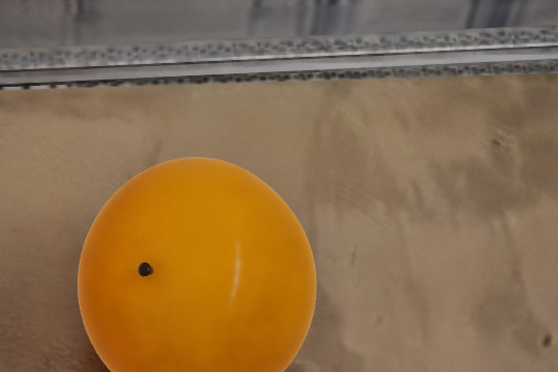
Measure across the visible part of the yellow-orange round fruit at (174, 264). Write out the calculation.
Real size ≈ 7.3 cm
Endpoints: (78, 264), (315, 264)
Size in pixels = 315 - 78 = 237 px
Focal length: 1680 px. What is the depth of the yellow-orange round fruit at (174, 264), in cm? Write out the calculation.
Depth = focal length * real size / size in pixels = 1680 * 7.3 / 237 = 51.7 cm
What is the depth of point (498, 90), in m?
0.642
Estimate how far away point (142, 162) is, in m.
0.608
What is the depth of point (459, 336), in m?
0.578
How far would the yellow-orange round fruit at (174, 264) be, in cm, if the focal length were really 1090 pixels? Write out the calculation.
Depth = focal length * real size / size in pixels = 1090 * 7.3 / 237 = 33.6 cm
